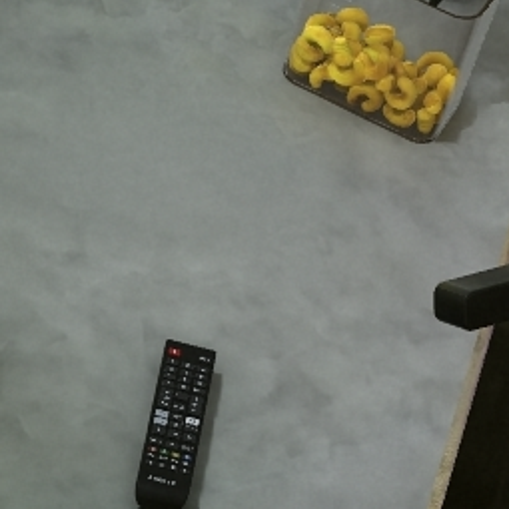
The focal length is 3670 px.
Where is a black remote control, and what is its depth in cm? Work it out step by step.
Position in the image: (190, 402)
Endpoints: (147, 422), (201, 432)
Size in the image = sqrt((201 - 147)**2 + (432 - 422)**2) = 55 px
Physical size ~ 4.2 cm
Depth = focal length * physical size / size in the image = 3670 * 4.2 / 55 = 280.3 cm
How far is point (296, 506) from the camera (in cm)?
285.3
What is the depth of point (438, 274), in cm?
310.2
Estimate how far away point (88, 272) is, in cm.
298.4
